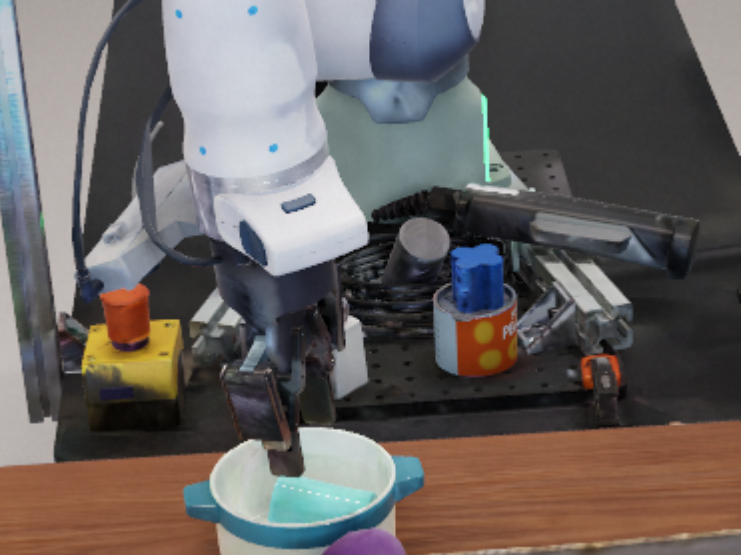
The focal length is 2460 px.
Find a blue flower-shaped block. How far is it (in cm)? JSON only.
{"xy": [484, 290], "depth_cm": 190.6}
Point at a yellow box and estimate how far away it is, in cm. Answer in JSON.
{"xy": [142, 396], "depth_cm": 191.9}
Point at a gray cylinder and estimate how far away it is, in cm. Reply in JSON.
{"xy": [420, 240], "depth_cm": 199.3}
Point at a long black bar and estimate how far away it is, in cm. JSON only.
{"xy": [664, 244], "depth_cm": 196.5}
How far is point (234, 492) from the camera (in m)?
1.695
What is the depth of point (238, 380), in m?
1.522
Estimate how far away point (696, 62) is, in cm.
244.6
